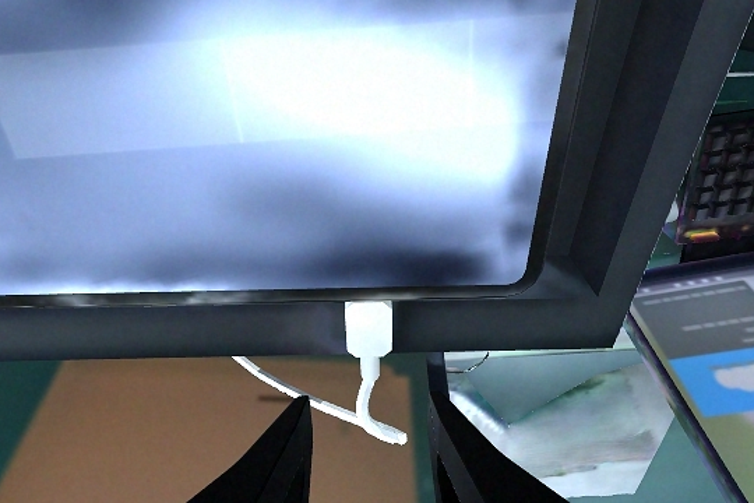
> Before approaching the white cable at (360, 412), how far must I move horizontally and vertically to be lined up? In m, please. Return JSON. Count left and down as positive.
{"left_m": 0.003, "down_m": 0.016}
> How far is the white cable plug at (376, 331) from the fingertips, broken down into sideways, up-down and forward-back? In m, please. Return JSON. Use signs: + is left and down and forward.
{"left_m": -0.002, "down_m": -0.016, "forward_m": 0.013}
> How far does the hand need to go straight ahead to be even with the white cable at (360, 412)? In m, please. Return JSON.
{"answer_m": 0.016}
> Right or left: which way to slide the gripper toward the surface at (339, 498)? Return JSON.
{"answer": "left"}
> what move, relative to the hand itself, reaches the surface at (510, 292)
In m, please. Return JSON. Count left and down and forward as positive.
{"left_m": -0.036, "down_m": -0.029, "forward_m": 0.010}
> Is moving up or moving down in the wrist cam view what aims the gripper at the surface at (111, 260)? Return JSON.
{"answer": "up"}
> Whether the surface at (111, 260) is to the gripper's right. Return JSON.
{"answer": false}
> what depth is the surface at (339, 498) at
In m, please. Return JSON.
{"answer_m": 0.344}
